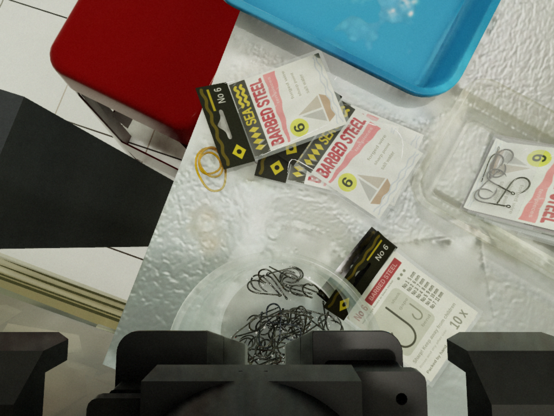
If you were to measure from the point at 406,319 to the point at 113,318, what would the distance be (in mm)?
765

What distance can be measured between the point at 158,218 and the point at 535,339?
2.154 feet

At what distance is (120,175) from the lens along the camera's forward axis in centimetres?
49.0

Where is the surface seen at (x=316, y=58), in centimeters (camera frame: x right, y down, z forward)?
(3.2, -12.2, 27.7)

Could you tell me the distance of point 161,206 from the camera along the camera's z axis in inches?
26.44

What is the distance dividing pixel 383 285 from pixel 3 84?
4.464ft

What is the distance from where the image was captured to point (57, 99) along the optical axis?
3.572 ft

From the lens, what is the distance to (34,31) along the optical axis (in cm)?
111.6

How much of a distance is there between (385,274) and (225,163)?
15.2 centimetres

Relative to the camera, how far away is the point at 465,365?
0.289ft

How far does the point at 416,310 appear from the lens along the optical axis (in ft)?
0.861

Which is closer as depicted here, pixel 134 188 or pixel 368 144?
pixel 368 144

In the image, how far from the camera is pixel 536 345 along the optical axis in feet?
0.301

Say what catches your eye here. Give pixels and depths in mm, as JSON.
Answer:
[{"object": "rubber band", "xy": [204, 172], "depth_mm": 279}, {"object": "clear plastic box", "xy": [494, 105], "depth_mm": 266}]

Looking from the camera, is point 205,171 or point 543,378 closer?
point 543,378

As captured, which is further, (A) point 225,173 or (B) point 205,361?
(A) point 225,173

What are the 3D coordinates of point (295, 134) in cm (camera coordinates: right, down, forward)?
(1.4, -5.9, 27.0)

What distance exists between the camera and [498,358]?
8.6cm
